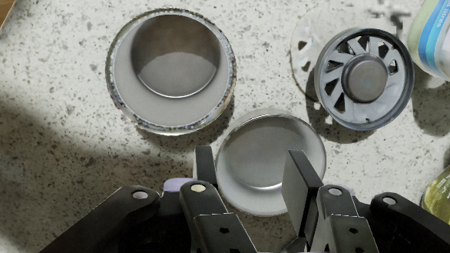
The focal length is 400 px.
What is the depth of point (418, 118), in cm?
40.3
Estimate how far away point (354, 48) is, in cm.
32.6
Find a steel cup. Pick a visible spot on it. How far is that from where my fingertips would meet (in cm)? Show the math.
Where the fingertips would meet: at (247, 167), depth ≈ 17.5 cm
Steel cup: at (170, 64), depth ≈ 39.0 cm
Forward = object depth - fingertip depth = 39.0 - 17.5 = 21.5 cm
Right of the fingertips ≈ -4.2 cm
Down from the fingertips ≈ -8.0 cm
Straight-line distance = √(forward² + right² + down²) = √(21.5² + (-4.2)² + (-8.0)²) = 23.3 cm
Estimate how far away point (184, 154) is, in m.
0.42
